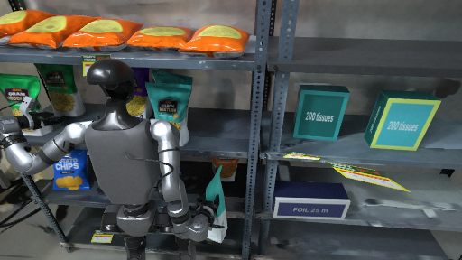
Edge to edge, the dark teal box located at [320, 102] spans 7.9 in.
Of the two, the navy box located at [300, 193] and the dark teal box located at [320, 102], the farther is the navy box.
